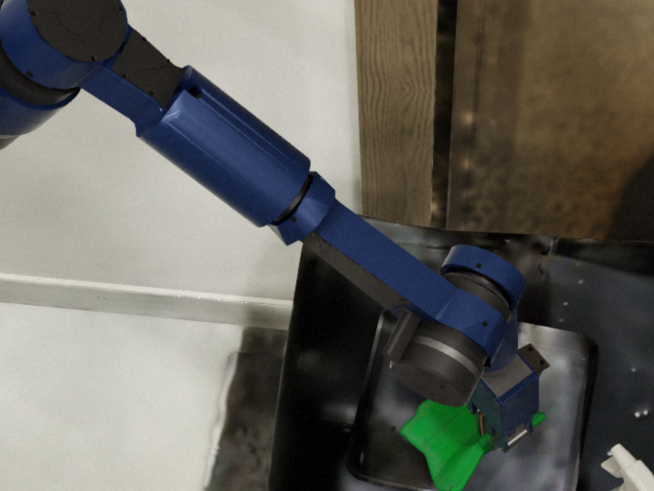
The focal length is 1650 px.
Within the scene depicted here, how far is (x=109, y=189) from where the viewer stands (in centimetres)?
190.5

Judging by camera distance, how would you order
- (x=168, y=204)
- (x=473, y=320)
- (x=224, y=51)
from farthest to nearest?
(x=168, y=204), (x=224, y=51), (x=473, y=320)

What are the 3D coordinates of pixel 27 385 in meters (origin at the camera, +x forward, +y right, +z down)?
(2.135, -0.386, 0.181)

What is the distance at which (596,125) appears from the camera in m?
1.807

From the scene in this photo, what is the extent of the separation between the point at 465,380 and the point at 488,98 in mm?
657

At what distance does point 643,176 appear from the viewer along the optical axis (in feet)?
6.227

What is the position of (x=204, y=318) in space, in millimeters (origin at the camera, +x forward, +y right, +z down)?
(2159, -160, 96)

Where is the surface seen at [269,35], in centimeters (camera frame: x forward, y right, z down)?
(159.9, -5.5, -20.1)

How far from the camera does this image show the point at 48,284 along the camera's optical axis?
212.7 centimetres

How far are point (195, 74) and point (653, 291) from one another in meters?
0.722

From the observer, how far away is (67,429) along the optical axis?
6.903 ft

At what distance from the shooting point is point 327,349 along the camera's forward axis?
1638 millimetres

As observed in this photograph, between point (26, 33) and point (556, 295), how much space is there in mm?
765

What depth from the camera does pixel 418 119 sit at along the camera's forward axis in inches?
65.18

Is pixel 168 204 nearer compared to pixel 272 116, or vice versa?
pixel 272 116

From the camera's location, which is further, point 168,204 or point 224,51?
point 168,204

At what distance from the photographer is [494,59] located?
1.703m

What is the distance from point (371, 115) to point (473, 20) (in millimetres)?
138

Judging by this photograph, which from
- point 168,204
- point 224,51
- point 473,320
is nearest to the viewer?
point 473,320

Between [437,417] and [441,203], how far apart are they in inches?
12.72

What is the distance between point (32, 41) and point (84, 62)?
1.36 inches

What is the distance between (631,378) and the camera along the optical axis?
1.622 m
